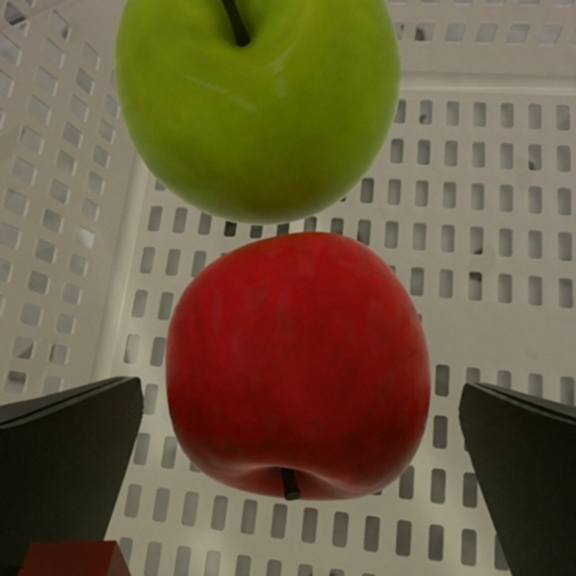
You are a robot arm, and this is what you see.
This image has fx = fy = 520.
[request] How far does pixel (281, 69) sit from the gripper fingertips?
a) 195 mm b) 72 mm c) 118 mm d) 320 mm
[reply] b
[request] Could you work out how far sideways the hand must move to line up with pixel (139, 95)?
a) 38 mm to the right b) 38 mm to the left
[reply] b
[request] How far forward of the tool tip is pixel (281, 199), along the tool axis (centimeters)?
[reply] 3.0 cm
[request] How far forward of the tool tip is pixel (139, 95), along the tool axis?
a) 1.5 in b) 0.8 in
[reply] a
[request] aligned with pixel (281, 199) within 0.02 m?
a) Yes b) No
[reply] b
